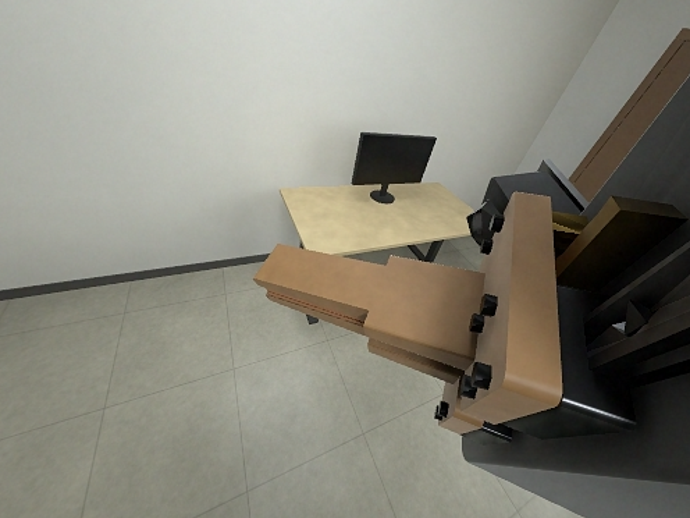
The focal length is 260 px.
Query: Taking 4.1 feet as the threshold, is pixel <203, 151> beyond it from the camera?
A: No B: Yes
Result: B
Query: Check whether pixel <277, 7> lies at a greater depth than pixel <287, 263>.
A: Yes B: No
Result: A
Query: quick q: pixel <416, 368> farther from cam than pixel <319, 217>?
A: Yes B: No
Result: B
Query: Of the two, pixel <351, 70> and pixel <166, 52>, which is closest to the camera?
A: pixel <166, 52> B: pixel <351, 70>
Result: A
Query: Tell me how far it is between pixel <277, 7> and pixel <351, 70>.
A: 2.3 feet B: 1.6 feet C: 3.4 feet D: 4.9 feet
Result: B
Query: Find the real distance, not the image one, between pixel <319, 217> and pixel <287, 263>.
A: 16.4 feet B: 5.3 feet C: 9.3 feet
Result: B
